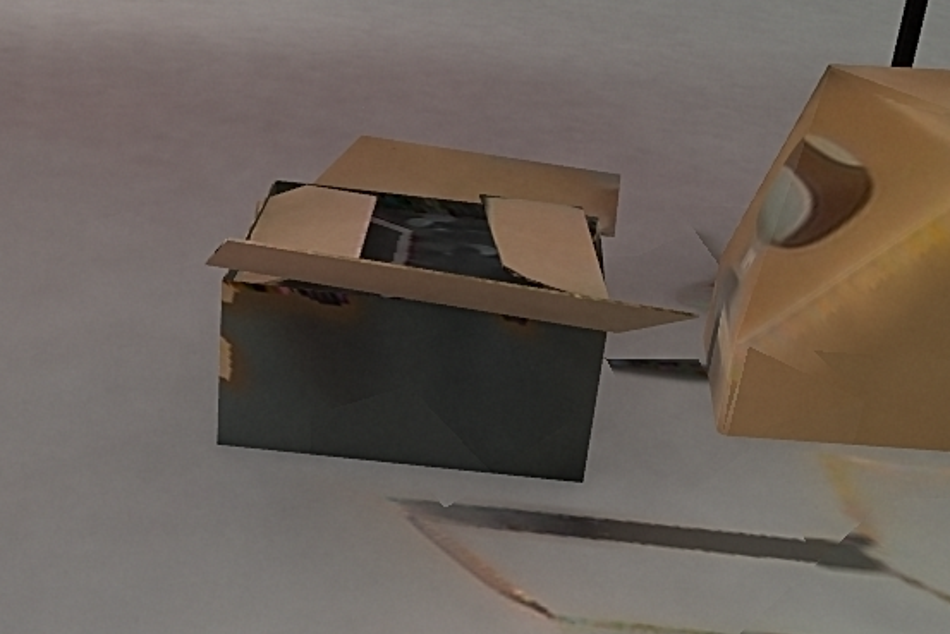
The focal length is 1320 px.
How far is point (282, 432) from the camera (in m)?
1.592
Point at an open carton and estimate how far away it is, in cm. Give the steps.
Position in the image: (442, 354)
Edge pixels: (221, 283), (648, 327)
Span in the image = sqrt((648 - 221)^2 + (327 - 283)^2) = 429 px
Actual span ≈ 49.0 cm
Depth = focal length * actual span / span in the image = 1320 * 49.0 / 429 = 150.8 cm
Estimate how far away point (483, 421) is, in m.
1.586
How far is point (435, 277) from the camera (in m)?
1.409
